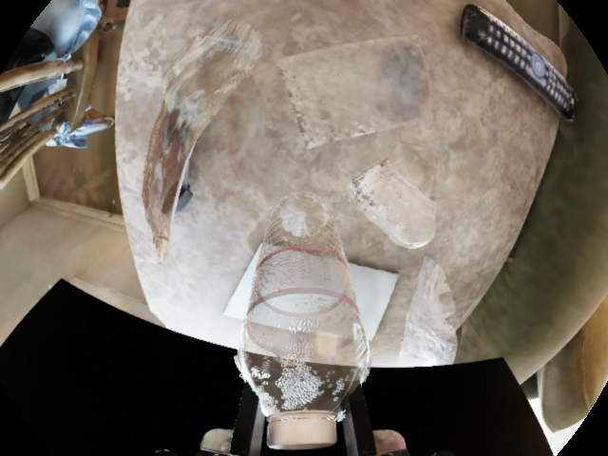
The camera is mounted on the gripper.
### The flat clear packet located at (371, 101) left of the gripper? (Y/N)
N.

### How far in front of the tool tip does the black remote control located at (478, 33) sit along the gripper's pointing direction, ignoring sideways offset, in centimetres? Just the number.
10.1

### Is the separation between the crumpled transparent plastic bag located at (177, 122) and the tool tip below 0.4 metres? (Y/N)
Y.

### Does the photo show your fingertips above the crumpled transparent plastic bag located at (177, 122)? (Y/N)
N.

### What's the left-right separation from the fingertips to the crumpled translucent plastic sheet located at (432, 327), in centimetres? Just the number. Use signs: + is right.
18.0

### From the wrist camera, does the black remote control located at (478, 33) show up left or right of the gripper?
right

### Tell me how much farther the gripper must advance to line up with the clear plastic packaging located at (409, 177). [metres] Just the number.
0.128

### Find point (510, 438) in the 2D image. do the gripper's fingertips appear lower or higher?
Higher.

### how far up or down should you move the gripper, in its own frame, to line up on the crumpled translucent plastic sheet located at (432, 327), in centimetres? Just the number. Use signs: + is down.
11.3

